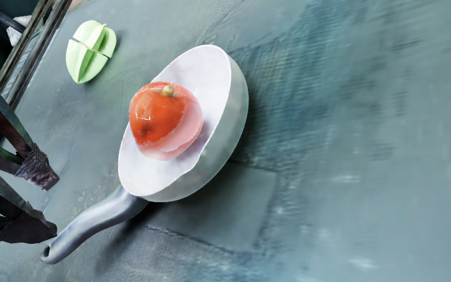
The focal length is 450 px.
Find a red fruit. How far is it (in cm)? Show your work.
Position in the image: (157, 123)
Edge pixels: (135, 95), (187, 147)
Apparent size = sqrt((187 - 135)^2 + (147 - 95)^2) = 74 px
Actual size: about 5.0 cm
Depth = focal length * actual size / apparent size = 450 * 5.0 / 74 = 30.4 cm
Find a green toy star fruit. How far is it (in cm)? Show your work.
Position in the image: (96, 37)
Edge pixels: (79, 26), (115, 44)
Apparent size = sqrt((115 - 79)^2 + (44 - 26)^2) = 40 px
Actual size: about 4.6 cm
Depth = focal length * actual size / apparent size = 450 * 4.6 / 40 = 51.8 cm
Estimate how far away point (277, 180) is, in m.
0.256
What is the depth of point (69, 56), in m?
0.545
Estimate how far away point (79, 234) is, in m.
0.326
